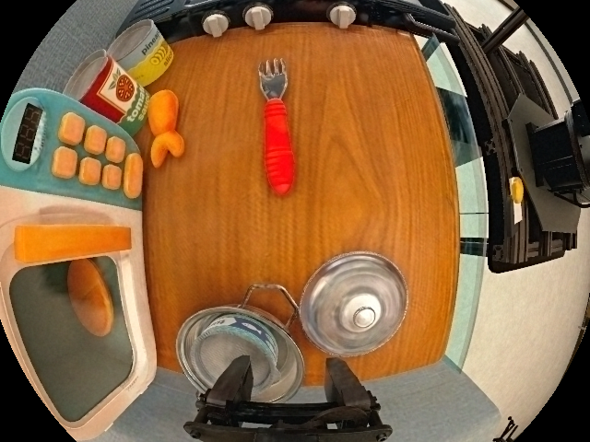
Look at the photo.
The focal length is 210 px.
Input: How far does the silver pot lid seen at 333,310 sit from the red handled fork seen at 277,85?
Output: Roughly 194 mm in a straight line.
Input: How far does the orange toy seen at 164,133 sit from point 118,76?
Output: Roughly 75 mm in a straight line.
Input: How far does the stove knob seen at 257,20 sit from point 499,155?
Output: Roughly 326 mm in a straight line.
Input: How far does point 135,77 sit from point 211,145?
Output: Roughly 140 mm in a straight line.
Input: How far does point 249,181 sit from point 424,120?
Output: Roughly 178 mm in a straight line.
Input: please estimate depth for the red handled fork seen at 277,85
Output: 165 mm or so.
